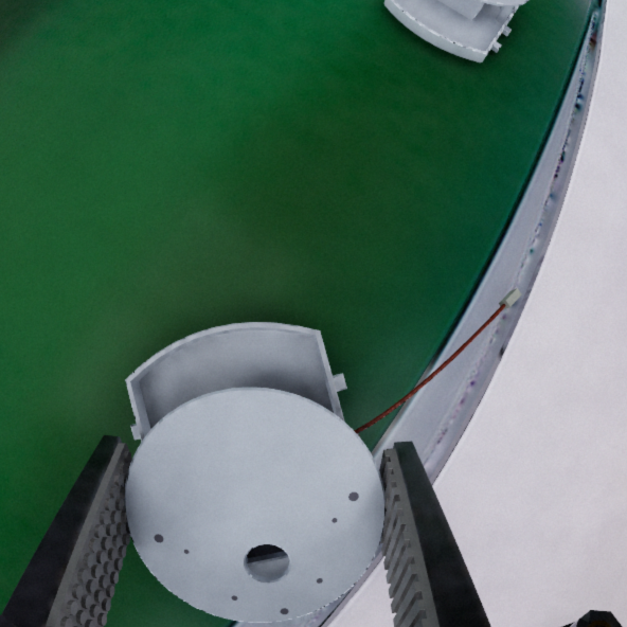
Question: what depth is the spot at (x=481, y=186) at
Give it in millimeters. Digits only.
Answer: 169

Question: How far away from the viewer does the spot at (x=622, y=234) sit, in millimeters? Digits only.
Answer: 164

Question: From the camera's point of view, is the spot at (x=142, y=22) or the white plastic housing seen at (x=220, y=440) farther away?
Answer: spot at (x=142, y=22)

Question: Find the distance between the spot at (x=376, y=560) and the camera. Give it in millimeters. Digits only.
Answer: 147

